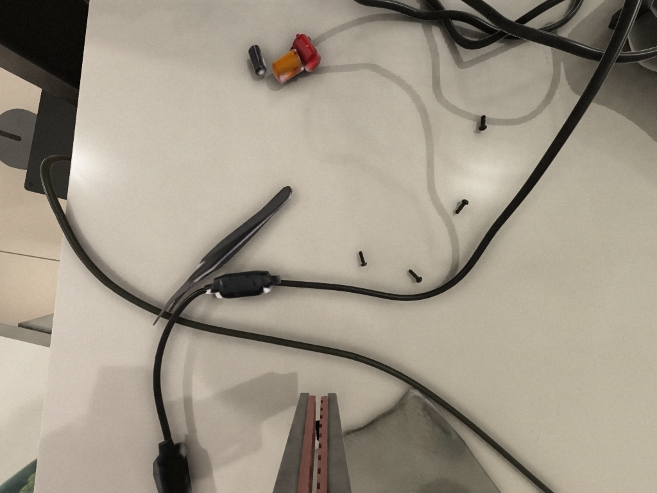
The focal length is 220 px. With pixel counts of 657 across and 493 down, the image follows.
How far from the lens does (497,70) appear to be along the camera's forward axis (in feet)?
0.413

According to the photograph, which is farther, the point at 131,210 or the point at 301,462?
the point at 131,210

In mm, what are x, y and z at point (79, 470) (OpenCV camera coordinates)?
(-159, 143, 137)

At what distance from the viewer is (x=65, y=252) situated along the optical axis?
132mm

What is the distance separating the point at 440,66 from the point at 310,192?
0.106m

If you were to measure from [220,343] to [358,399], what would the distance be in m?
0.093

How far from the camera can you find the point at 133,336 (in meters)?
0.134

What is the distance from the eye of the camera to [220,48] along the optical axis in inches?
4.98

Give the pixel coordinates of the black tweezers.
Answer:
(272, 206)

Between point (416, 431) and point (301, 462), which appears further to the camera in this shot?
point (416, 431)

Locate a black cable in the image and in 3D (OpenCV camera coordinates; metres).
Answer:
(231, 288), at (-0.054, 0.024, 0.121)

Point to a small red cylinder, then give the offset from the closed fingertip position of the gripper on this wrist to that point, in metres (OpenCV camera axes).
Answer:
(303, 48), offset (-0.009, -0.185, 0.017)

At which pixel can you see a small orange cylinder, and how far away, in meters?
[289, 65], 0.117 meters

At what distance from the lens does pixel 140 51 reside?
12.7 centimetres

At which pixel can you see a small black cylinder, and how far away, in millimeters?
(257,56), 120 millimeters

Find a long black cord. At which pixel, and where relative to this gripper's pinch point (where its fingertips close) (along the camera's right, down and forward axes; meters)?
(337, 351), offset (0.010, -0.016, 0.030)

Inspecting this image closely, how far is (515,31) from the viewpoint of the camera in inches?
3.77

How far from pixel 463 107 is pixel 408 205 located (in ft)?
0.214

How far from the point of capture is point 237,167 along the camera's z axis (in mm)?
129

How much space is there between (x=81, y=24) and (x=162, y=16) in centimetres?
44.1

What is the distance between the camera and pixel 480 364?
0.436ft

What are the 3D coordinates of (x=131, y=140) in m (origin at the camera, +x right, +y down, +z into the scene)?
(-0.118, -0.064, 0.129)

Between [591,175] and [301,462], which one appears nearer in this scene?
[301,462]
